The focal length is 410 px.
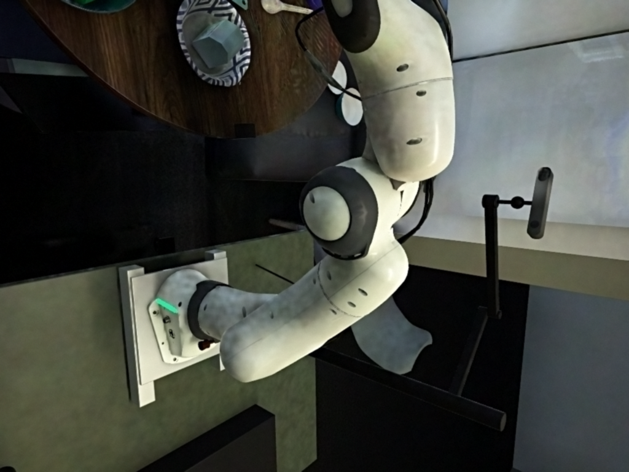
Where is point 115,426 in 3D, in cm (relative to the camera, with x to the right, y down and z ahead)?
(-45.4, 43.4, 93.2)

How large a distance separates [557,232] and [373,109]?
178.0 centimetres

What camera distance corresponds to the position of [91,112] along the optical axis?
0.993 m

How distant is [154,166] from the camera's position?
179.6 cm

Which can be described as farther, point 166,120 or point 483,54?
point 483,54

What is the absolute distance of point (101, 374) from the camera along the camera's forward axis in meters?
0.897

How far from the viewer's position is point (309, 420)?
4.805 feet

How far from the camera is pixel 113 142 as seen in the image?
5.443 ft

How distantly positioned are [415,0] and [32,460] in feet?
7.106

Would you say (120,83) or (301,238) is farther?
(301,238)

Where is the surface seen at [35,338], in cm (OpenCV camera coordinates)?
(-54.2, 19.9, 79.6)

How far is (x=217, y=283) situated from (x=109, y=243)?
1.025 metres

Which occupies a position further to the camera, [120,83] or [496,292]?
[496,292]

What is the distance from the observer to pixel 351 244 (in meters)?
0.503

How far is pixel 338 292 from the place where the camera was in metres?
0.585

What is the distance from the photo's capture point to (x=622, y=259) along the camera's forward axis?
174.9cm

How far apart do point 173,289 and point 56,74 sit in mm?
562
